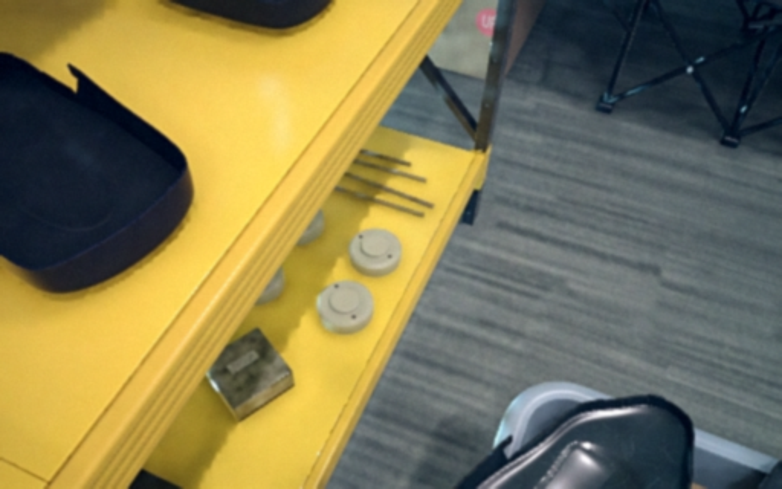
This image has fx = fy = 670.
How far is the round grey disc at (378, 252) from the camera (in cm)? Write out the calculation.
Real size: about 9.2 cm
Opposite edges: (348, 252), (401, 252)
Size in the image = 401 - 348 = 53 px
Depth = focal length * real size / size in the image = 670 * 9.2 / 53 = 116.3 cm
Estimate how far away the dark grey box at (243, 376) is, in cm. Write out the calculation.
Real size: about 10.3 cm
Opposite edges: (218, 393), (279, 353)
Size in the image = sqrt((279 - 218)^2 + (393 - 353)^2) = 73 px
Depth = focal length * real size / size in the image = 670 * 10.3 / 73 = 94.5 cm
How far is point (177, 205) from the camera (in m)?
0.465
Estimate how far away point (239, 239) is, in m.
0.484
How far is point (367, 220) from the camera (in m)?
1.225
